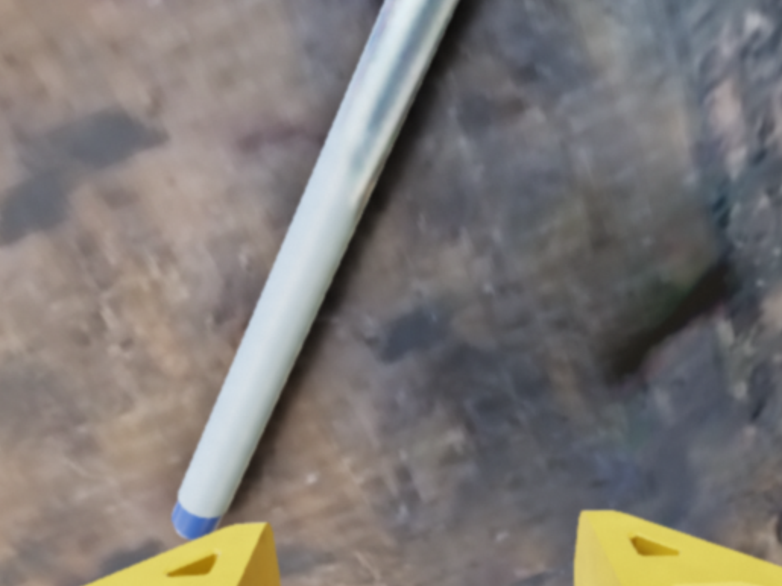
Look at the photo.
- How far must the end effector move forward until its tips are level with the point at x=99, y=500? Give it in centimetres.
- ~3.4 centimetres
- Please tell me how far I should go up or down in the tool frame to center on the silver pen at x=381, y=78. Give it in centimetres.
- 5.1 centimetres up
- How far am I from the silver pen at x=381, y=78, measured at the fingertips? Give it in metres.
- ~0.063 metres
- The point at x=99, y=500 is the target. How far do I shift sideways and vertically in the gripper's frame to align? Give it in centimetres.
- 6.1 centimetres left; 2.4 centimetres down
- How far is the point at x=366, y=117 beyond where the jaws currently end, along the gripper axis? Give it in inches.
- ~1.4 inches
